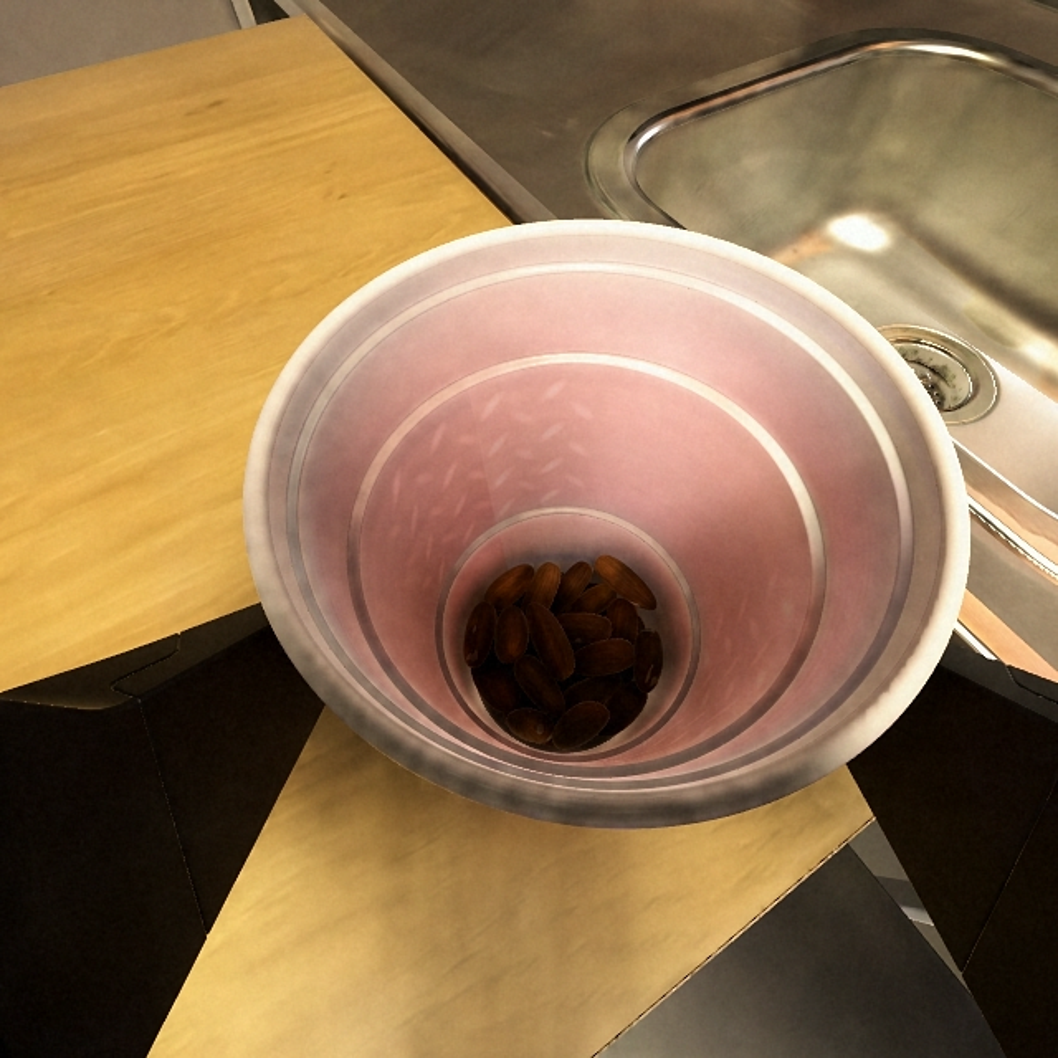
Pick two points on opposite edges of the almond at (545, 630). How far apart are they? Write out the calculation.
Real span ≈ 2.5 cm
Edge pixels: (533, 601), (566, 679)
Apparent span = sqrt((566 - 533)^2 + (679 - 601)^2) = 85 px
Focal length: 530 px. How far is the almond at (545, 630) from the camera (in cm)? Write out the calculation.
Distance from the camera = focal length * real span / apparent span = 530 * 2.5 / 85 = 15.6 cm
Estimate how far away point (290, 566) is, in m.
0.069
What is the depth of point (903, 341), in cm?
48.1
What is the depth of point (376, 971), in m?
0.143
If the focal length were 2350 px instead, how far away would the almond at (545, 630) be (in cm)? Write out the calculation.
Distance from the camera = focal length * real span / apparent span = 2350 * 2.5 / 85 = 69.1 cm
